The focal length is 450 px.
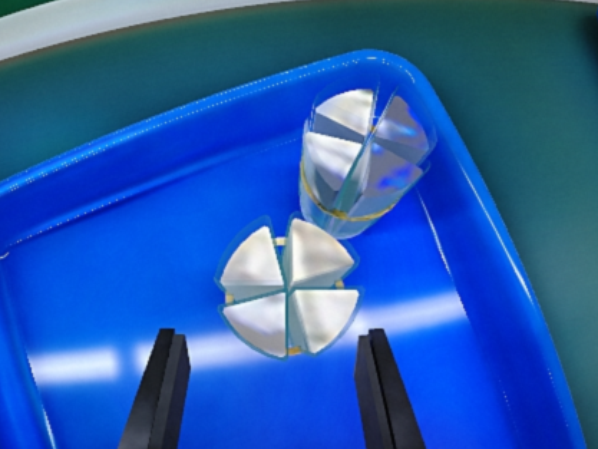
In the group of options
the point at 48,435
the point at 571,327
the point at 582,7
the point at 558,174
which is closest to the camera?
the point at 48,435

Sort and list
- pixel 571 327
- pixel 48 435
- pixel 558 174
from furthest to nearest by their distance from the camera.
pixel 558 174, pixel 571 327, pixel 48 435

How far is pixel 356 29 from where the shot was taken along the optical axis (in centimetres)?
24.5

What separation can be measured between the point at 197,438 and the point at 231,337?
4.9cm

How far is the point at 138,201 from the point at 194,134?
0.143 ft

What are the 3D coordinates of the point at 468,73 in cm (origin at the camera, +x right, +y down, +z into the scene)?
(10.0, -8.8, 24.3)

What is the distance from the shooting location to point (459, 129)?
9.15 inches

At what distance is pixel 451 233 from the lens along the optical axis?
0.675 ft

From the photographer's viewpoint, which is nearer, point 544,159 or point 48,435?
point 48,435

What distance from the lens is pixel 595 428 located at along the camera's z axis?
19.5cm

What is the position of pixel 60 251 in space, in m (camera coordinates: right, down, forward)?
(-0.115, 0.013, 0.198)

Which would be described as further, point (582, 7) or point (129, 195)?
point (582, 7)

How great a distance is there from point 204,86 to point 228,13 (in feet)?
0.175

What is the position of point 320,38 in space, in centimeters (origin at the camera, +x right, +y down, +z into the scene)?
(1.3, -10.6, 24.2)

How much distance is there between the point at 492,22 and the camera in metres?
0.257

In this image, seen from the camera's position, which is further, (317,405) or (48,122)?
(48,122)

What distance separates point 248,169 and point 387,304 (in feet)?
0.300

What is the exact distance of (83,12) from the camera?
0.781 feet

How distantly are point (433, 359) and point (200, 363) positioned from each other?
0.350 feet

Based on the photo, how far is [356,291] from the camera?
13.3 centimetres

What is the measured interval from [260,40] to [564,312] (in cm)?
22.3

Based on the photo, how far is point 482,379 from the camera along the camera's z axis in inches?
7.73

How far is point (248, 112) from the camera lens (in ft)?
0.655
